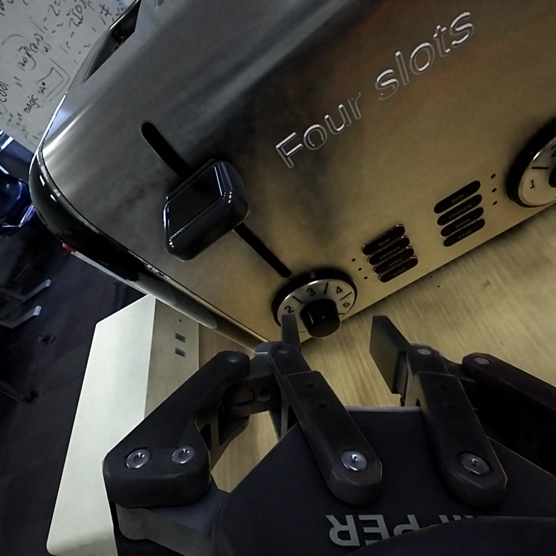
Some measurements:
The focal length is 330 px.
[request] Which of the two, the spot at 462,27 or the spot at 181,503, is further from the camera? Use a full sentence.
[reply] When the spot at 462,27 and the spot at 181,503 are compared by camera distance, the farther is the spot at 462,27.
[request] Please identify which of the spot at 461,490 and the spot at 208,397 is nearest the camera. Use a full sentence.
[reply] Of the spot at 461,490 and the spot at 208,397, the shallower in depth is the spot at 461,490.
[request] Which is the more faraway one, the spot at 166,378 or the spot at 131,194? Use a full sentence.
[reply] Looking at the spot at 166,378 and the spot at 131,194, the one further back is the spot at 166,378.
[request] The spot at 180,478 is how far from the camera? Use a full sentence.
[reply] The spot at 180,478 has a depth from the camera of 7.0 centimeters.
[request] So how far is the spot at 180,478 from the spot at 181,503? Use a full sentence.
[reply] As the crow flies, the spot at 180,478 to the spot at 181,503 is 0.7 centimeters.
